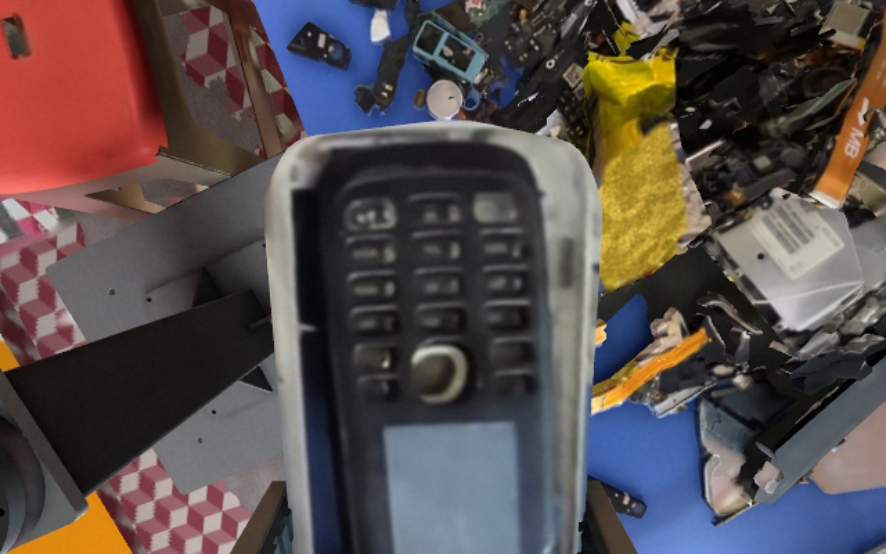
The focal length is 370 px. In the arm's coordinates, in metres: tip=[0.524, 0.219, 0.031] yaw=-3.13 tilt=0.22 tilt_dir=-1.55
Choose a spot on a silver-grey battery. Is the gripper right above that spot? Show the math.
Silver-grey battery: pixel (799, 288)
Going straight down, the gripper lands at: (439, 354)
Gap right in the image ≈ 0.140 m
Gap up in the image ≈ 0.043 m
Image right, in the arm's axes = (cos(yaw), sin(yaw)) = (cos(-3.13), sin(-3.13)) = (-1.000, -0.012)
Image up, in the arm's axes = (-sin(yaw), cos(yaw)) = (0.012, -1.000)
Move = gap right × image right + gap up × image up = 0.140 × (-1.000, -0.012) + 0.043 × (0.012, -1.000) = (-0.139, -0.045) m
Target = tip + move = (0.524, 0.219) + (-0.139, -0.045) = (0.385, 0.174) m
Length of the move = √((-0.139)² + (-0.045)²) = 0.146 m
Lined up (within 0.02 m)? 0.146 ≥ 0.02, so no
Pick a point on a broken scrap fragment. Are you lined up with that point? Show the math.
Broken scrap fragment: pixel (724, 484)
Going straight down, the gripper lands at: (439, 354)
Gap right in the image ≈ 0.155 m
Gap up in the image ≈ -0.073 m
Image right, in the arm's axes = (cos(yaw), sin(yaw)) = (cos(-3.13), sin(-3.13)) = (-1.000, -0.012)
Image up, in the arm's axes = (-sin(yaw), cos(yaw)) = (0.012, -1.000)
Move = gap right × image right + gap up × image up = 0.155 × (-1.000, -0.012) + (-0.073) × (0.012, -1.000) = (-0.156, 0.071) m
Target = tip + move = (0.524, 0.219) + (-0.156, 0.071) = (0.368, 0.290) m
Length of the move = √((-0.156)² + 0.071²) = 0.171 m
Lined up (within 0.02 m)? 0.171 ≥ 0.02, so no
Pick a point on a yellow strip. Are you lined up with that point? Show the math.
Yellow strip: pixel (647, 197)
Going straight down, the gripper lands at: (439, 354)
Gap right in the image ≈ 0.085 m
Gap up in the image ≈ 0.079 m
Image right, in the arm's axes = (cos(yaw), sin(yaw)) = (cos(-3.13), sin(-3.13)) = (-1.000, -0.012)
Image up, in the arm's axes = (-sin(yaw), cos(yaw)) = (0.012, -1.000)
Move = gap right × image right + gap up × image up = 0.085 × (-1.000, -0.012) + 0.079 × (0.012, -1.000) = (-0.084, -0.080) m
Target = tip + move = (0.524, 0.219) + (-0.084, -0.080) = (0.440, 0.139) m
Length of the move = √((-0.084)² + (-0.080)²) = 0.116 m
Lined up (within 0.02 m)? 0.116 ≥ 0.02, so no
